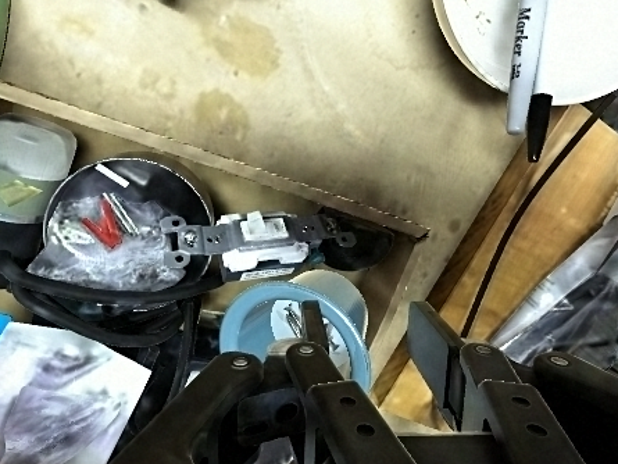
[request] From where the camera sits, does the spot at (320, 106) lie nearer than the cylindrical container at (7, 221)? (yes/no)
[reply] no
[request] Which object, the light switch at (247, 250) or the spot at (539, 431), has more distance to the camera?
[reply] light switch at (247, 250)
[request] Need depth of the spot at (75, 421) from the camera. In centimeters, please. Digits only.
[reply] 21
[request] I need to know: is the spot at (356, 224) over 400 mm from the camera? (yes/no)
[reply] no
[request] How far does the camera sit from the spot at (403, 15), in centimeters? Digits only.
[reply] 23
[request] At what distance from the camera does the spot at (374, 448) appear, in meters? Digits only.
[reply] 0.08
